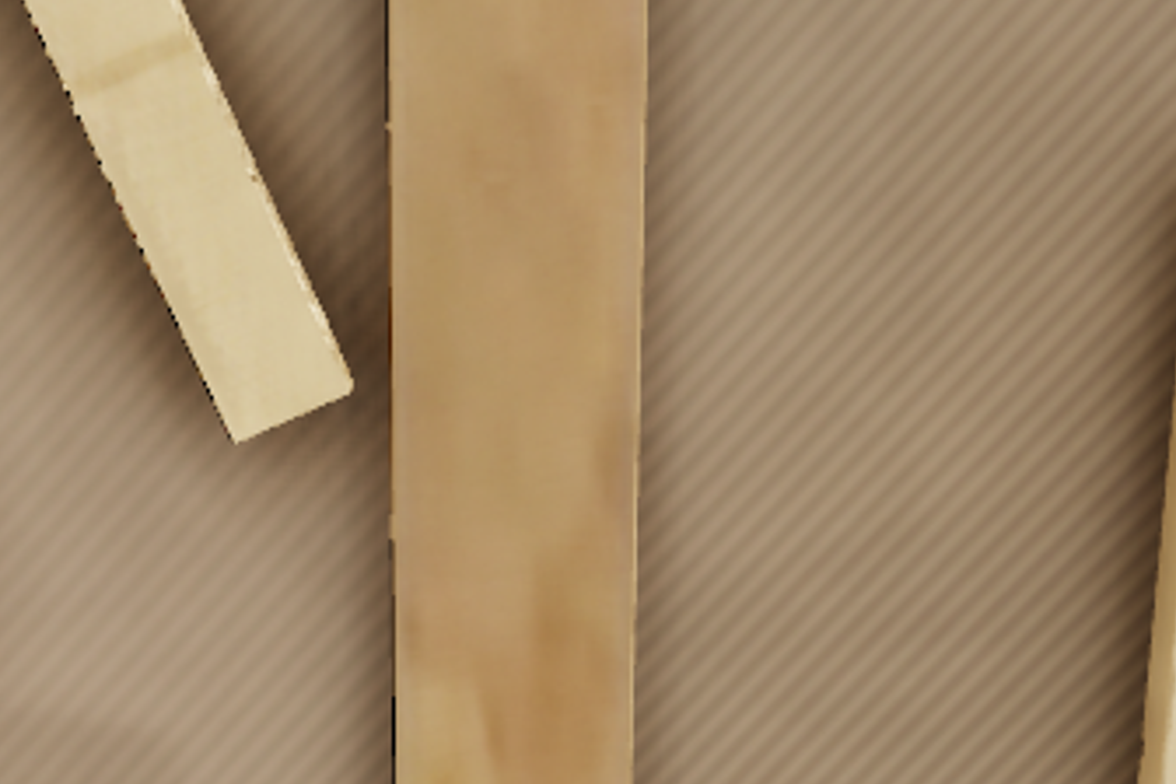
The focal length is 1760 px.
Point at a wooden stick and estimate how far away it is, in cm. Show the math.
Pixel: (89, 1)
Endpoints: (77, 120), (206, 59)
Size in the image = √((206 - 77)² + (120 - 59)²) = 143 px
True size ≈ 1.0 cm
Depth = focal length × true size / size in the image = 1760 × 1.0 / 143 = 12.3 cm
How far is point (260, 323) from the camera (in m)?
0.129
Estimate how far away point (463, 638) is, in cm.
13.7
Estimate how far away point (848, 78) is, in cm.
13.2
